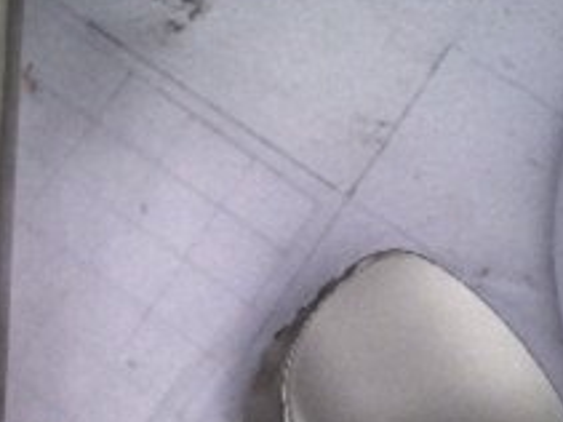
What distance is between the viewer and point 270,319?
0.279m

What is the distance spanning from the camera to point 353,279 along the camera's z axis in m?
0.262

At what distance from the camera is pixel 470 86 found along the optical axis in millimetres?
320

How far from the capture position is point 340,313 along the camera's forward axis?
263 mm

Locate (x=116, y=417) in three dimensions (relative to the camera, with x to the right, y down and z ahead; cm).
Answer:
(-4.6, 5.8, 25.7)

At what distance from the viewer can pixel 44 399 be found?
25.3cm

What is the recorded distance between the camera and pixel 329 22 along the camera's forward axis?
31.3 cm

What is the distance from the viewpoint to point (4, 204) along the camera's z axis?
0.187 m

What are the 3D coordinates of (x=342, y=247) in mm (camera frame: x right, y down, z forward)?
(17, 11, 292)

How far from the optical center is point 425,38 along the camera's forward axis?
321mm

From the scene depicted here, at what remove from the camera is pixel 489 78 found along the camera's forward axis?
1.059ft
